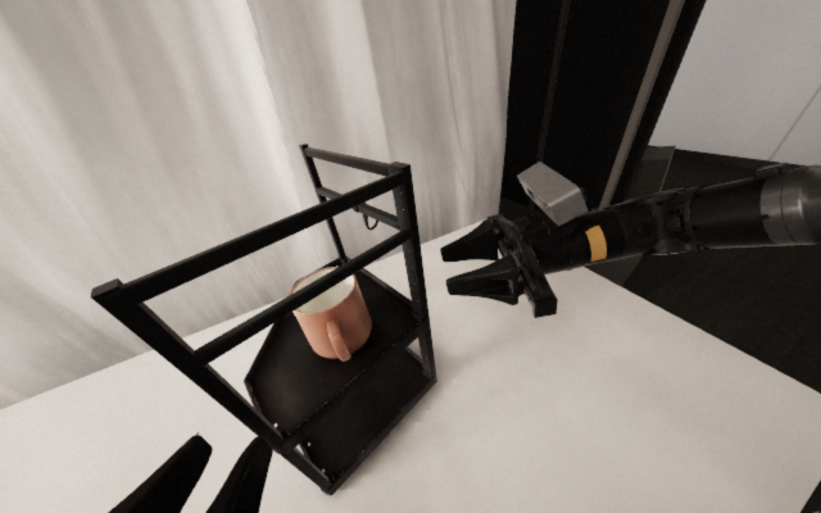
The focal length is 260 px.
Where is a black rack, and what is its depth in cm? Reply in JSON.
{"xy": [329, 393], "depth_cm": 29.5}
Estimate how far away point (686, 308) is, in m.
1.37
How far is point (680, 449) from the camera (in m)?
0.35
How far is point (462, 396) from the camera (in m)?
0.43
